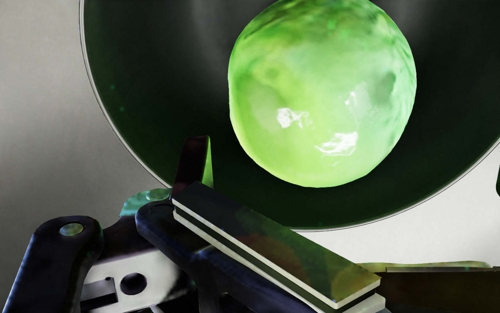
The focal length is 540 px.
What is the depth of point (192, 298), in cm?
12.3
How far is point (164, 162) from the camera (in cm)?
23.3
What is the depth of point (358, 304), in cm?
8.1
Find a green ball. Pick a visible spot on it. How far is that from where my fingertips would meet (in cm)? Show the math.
Where the fingertips would meet: at (347, 144), depth ≈ 17.5 cm
Green ball: at (315, 84), depth ≈ 19.3 cm
Ahead = object depth - fingertip depth = 19.3 - 17.5 = 1.8 cm
Right of the fingertips ≈ -0.8 cm
Down from the fingertips ≈ -2.2 cm
Distance = sqrt(ahead^2 + right^2 + down^2) = sqrt(1.8^2 + (-0.8)^2 + (-2.2)^2) = 3.0 cm
